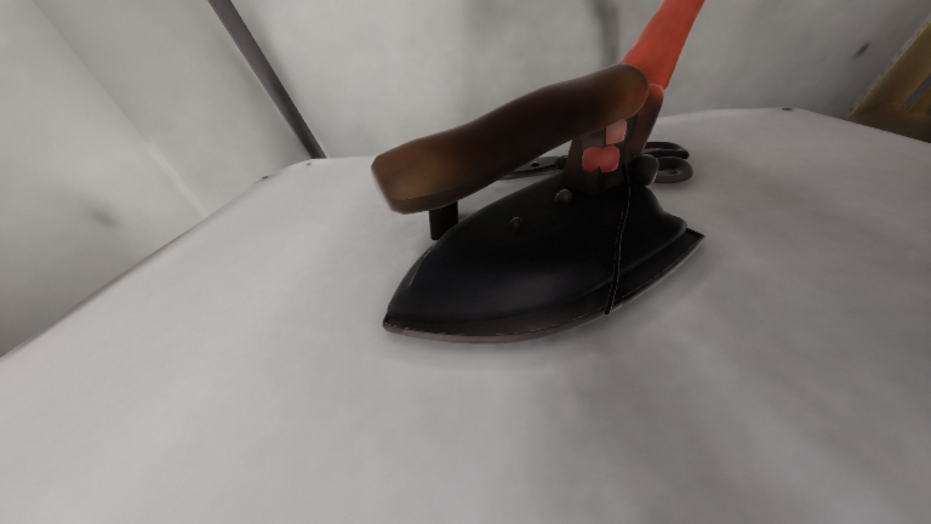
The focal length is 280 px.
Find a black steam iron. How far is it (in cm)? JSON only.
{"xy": [519, 250], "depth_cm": 16.7}
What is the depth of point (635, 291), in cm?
16.3
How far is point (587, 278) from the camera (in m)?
0.167
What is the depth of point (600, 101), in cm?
15.8
